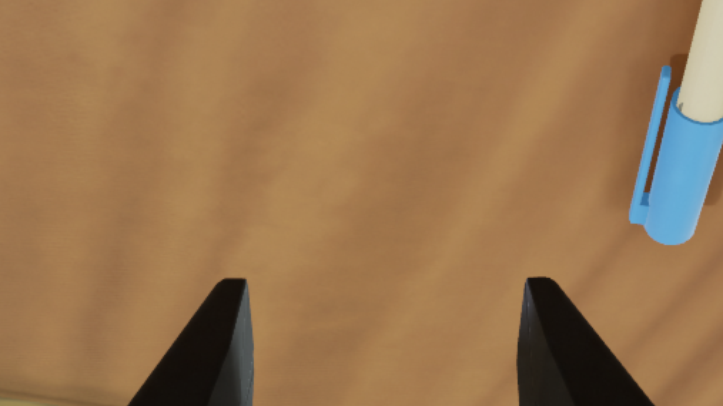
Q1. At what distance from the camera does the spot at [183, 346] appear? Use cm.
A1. 11.8 cm

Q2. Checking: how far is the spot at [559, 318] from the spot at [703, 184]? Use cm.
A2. 11.8 cm

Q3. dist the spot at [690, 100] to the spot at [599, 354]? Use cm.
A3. 11.1 cm

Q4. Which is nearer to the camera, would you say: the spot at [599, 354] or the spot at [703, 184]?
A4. the spot at [599, 354]

